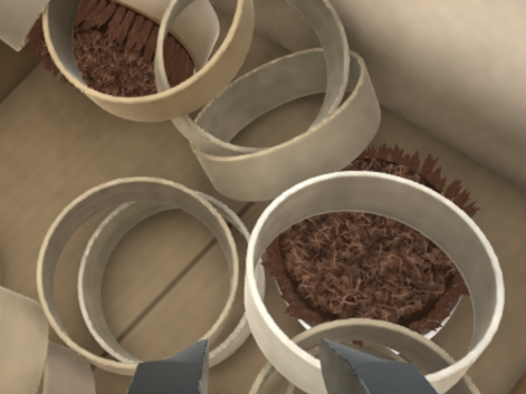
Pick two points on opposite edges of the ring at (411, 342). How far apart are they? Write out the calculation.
True size ≈ 5.2 cm
Opposite edges: (309, 328), (451, 356)
Size in the image = √((451 - 309)² + (356 - 328)²) = 145 px
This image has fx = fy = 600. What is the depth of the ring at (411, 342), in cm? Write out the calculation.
Distance = focal length × true size / size in the image = 600 × 5.2 / 145 = 21.5 cm
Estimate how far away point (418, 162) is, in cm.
26.4
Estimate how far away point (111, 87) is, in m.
0.33
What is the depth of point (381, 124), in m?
0.32
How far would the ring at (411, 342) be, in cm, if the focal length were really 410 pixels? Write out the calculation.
Distance = focal length × true size / size in the image = 410 × 5.2 / 145 = 14.7 cm
